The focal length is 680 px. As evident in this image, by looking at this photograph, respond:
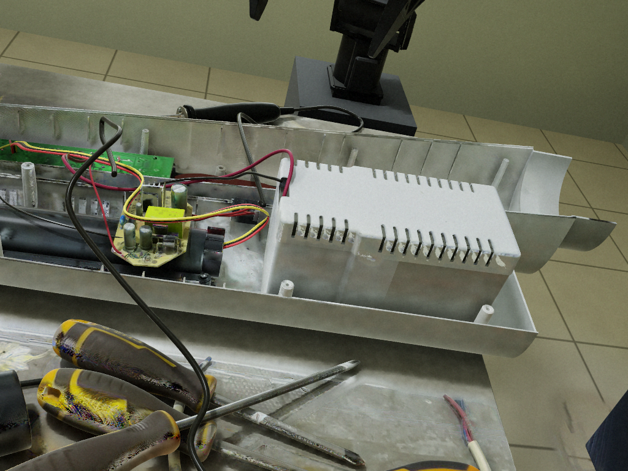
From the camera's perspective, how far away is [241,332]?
0.47m

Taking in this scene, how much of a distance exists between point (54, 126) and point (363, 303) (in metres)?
0.30

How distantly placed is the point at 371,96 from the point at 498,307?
0.37 meters

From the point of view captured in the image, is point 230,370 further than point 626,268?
No

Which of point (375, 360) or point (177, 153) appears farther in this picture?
point (177, 153)

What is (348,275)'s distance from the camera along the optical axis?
431mm

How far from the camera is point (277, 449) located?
39.8 centimetres

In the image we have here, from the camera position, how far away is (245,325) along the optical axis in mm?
471

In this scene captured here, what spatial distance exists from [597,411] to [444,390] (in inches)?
48.22

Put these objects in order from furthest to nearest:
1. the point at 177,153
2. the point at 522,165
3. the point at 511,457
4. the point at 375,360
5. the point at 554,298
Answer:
the point at 554,298, the point at 522,165, the point at 177,153, the point at 375,360, the point at 511,457

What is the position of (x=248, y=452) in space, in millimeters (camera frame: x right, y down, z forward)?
(-36, 121, 376)

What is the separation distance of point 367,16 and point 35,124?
36.6 centimetres

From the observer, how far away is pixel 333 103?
2.577 feet

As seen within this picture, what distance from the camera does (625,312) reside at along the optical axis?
1.85m

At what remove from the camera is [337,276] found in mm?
436

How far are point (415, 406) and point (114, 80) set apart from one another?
2.01 m

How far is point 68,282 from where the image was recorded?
42.0cm

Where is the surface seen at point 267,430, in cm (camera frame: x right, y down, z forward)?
(-2.8, 11.8, 40.7)

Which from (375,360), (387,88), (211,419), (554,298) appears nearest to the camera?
(211,419)

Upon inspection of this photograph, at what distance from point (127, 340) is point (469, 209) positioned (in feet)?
0.77

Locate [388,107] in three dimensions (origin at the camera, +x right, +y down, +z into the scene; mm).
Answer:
(89, -153, 811)

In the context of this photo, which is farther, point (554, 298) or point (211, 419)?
point (554, 298)

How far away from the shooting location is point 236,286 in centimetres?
49.4
